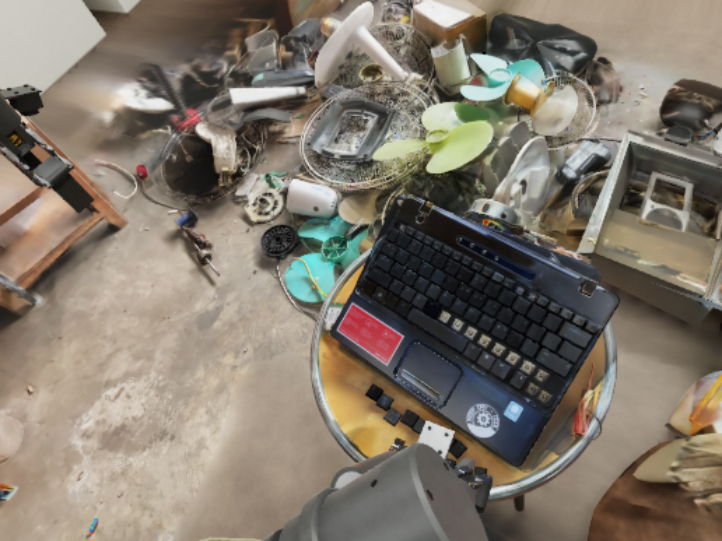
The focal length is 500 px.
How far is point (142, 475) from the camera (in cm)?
121.7
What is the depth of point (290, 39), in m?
1.866
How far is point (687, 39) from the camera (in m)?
1.567
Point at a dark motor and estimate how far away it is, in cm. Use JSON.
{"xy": [689, 95], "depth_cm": 135.3}
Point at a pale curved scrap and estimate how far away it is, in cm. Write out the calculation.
Pixel: (515, 176)
Edges: (489, 154), (547, 183)
Apparent size = √((547 − 489)² + (183 − 154)²) = 65 px
Actual size ≈ 16.3 cm
Depth = focal length × actual size / apparent size = 500 × 16.3 / 65 = 125.4 cm
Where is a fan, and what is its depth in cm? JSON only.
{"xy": [522, 77], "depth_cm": 136.7}
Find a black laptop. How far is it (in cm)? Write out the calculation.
Pixel: (538, 344)
Edges: (369, 262), (570, 383)
Apparent size = √((570 − 369)² + (383 − 262)²) = 235 px
Actual size ≈ 27.4 cm
Depth = focal length × actual size / apparent size = 500 × 27.4 / 235 = 58.3 cm
